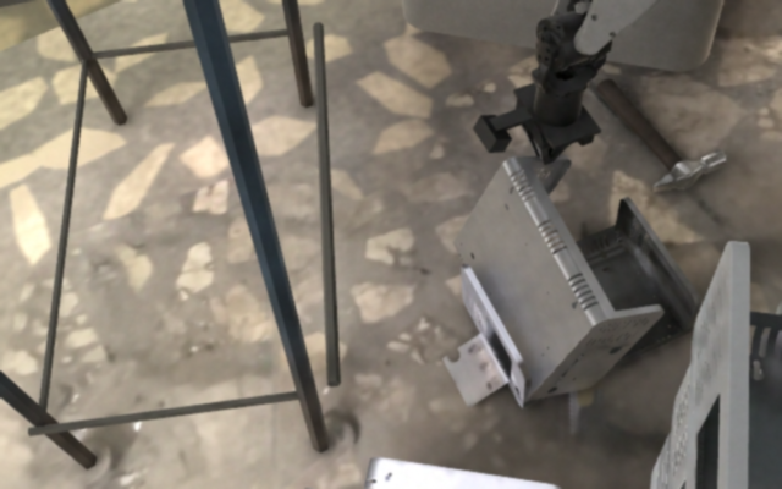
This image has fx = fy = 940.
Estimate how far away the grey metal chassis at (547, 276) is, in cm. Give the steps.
Actual size ≈ 28.6 cm
Edges: (489, 182), (607, 371)
Size in the image = √((607 − 489)² + (371 − 182)²) = 223 px
Depth = focal length × actual size ÷ size in the image = 940 × 28.6 ÷ 223 = 120.6 cm
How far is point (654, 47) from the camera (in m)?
1.421
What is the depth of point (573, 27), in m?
1.026
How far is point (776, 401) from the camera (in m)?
0.534
